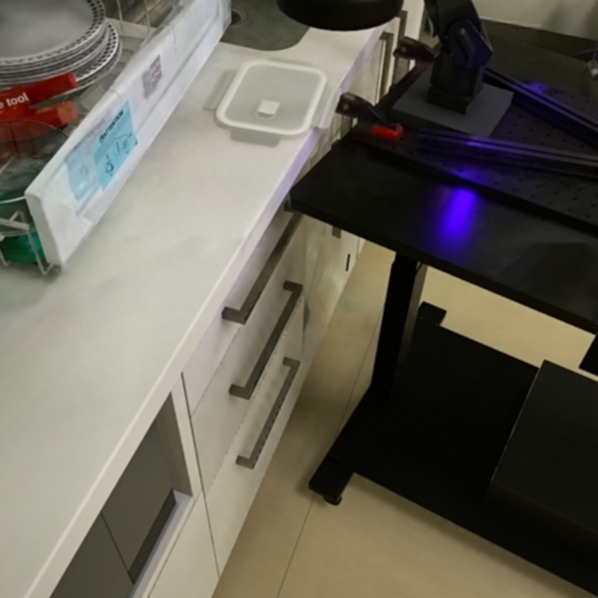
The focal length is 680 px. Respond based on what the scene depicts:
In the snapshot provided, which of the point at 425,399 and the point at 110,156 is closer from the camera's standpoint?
the point at 110,156

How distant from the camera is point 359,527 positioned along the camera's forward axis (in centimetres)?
142.3

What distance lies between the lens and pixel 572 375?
58.16 inches

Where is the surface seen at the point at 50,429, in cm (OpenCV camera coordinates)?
(-22.4, 11.8, 61.2)

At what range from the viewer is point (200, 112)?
96.2cm

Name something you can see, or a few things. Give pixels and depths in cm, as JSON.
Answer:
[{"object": "translucent lid", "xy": [267, 86], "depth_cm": 99.7}, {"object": "white wire dish rack", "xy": [58, 197], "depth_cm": 65.9}]

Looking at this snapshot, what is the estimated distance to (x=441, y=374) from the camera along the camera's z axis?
5.192 ft

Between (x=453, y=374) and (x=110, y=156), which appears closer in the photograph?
(x=110, y=156)

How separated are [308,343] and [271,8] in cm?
73.1

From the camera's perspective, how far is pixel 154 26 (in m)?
1.421

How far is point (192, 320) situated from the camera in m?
0.704

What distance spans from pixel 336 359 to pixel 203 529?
2.470ft

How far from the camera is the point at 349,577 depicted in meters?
1.350

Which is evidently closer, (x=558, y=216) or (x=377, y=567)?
(x=558, y=216)

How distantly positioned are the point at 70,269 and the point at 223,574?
84.7 centimetres

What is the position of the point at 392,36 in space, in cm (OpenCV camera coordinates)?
(17.8, -49.8, 130.9)

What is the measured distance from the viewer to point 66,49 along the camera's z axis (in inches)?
36.16

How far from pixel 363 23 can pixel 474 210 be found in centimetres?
76.3
